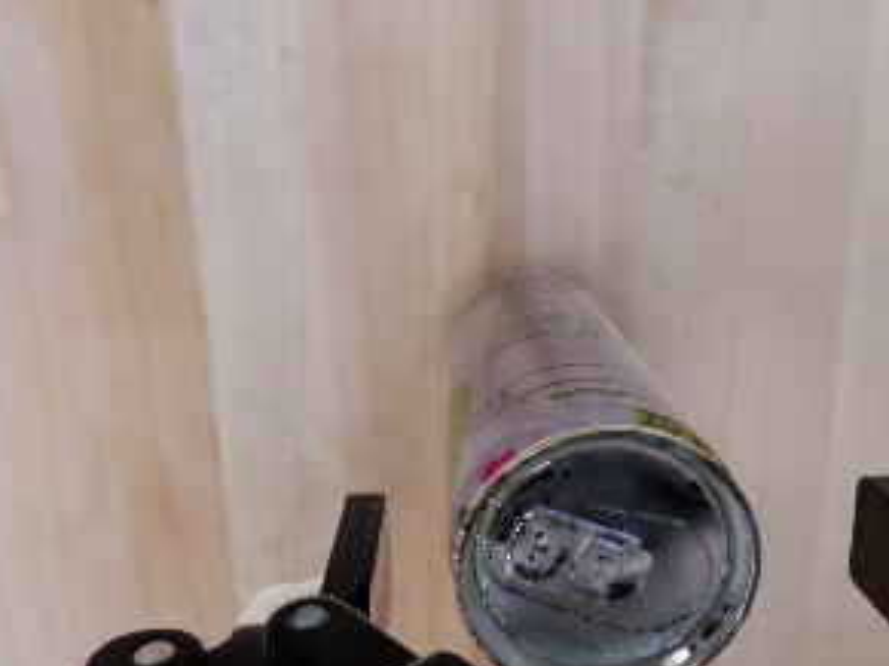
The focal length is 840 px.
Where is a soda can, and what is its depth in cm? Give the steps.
Position in the image: (563, 472)
Opposite edges: (446, 490), (736, 482)
Apparent size = √((736 − 446)² + (490 − 482)²) = 290 px
True size ≈ 4.9 cm
Depth = focal length × true size / apparent size = 840 × 4.9 / 290 = 14.2 cm
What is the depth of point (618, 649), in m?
0.148
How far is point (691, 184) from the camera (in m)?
0.255
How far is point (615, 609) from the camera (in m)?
0.145
